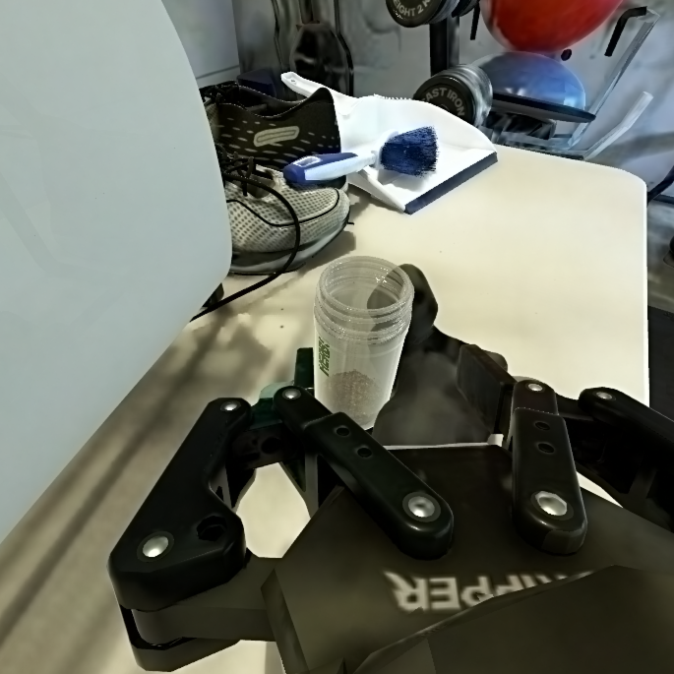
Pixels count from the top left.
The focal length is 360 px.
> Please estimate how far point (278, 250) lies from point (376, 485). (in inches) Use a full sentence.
The 3D distance between point (278, 250) and point (376, 485) comes to 10.9 in.
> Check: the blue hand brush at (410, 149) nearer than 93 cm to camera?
Yes.
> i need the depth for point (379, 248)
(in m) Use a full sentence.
Looking through the camera, point (379, 248) is about 0.370 m away.
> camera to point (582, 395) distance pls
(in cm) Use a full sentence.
Point (582, 395) is at a depth of 12.0 cm.
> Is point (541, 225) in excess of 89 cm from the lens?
No.
